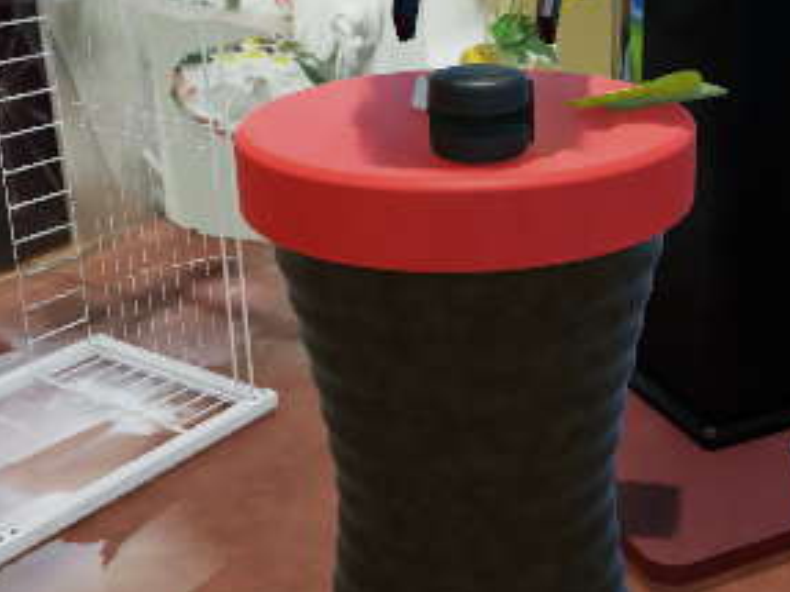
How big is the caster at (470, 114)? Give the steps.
Actual span ≈ 5.3 cm
Edges: (427, 114), (533, 114)
Apparent span = 533 − 427 = 106 px
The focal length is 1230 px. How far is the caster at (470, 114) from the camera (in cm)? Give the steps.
Distance from the camera = focal length × actual span / apparent span = 1230 × 5.3 / 106 = 61.5 cm
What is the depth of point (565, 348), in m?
0.646
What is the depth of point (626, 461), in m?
1.144
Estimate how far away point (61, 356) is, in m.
1.381
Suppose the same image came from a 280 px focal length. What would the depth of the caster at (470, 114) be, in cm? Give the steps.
Distance from the camera = focal length × actual span / apparent span = 280 × 5.3 / 106 = 14.0 cm
